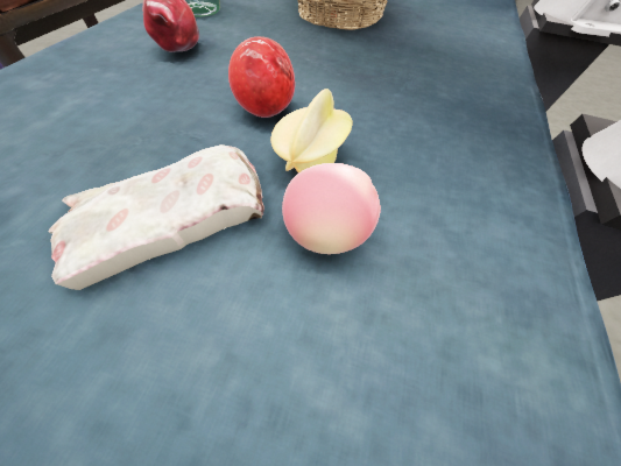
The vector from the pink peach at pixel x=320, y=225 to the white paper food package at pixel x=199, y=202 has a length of 9.7 centimetres.
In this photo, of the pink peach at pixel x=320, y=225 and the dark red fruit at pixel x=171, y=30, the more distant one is the dark red fruit.
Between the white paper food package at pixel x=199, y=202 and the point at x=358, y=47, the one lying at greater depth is the point at x=358, y=47.
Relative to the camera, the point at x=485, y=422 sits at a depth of 15.5 centimetres.
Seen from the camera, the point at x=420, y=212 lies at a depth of 23.8 centimetres.
